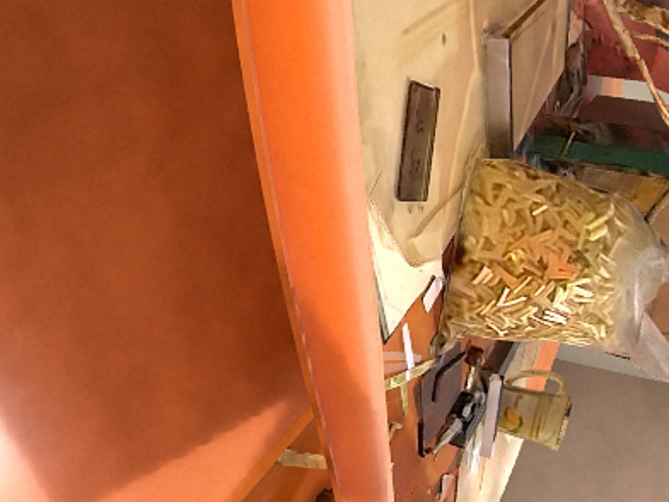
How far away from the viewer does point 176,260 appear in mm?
210

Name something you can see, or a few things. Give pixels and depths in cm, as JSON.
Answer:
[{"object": "small dark tag", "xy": [418, 113], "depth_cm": 36.4}]

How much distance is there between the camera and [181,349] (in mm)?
220

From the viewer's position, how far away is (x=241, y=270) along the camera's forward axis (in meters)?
0.242

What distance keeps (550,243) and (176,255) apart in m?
0.309

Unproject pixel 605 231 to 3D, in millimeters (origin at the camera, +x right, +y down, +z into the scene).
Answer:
(208, -14, 412)

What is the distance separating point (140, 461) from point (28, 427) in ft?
0.188

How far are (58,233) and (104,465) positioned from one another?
0.290ft

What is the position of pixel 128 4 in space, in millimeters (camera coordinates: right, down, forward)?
(-67, -76, 165)

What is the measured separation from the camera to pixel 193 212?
0.695ft

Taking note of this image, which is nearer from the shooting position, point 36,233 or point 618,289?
point 36,233

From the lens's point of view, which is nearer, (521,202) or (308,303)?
(308,303)

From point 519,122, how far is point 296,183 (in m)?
0.554

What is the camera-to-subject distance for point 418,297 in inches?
17.49

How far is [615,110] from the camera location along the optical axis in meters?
0.952

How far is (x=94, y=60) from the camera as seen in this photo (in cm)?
16.0

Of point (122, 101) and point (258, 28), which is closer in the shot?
point (258, 28)

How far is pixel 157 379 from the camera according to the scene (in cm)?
21.2
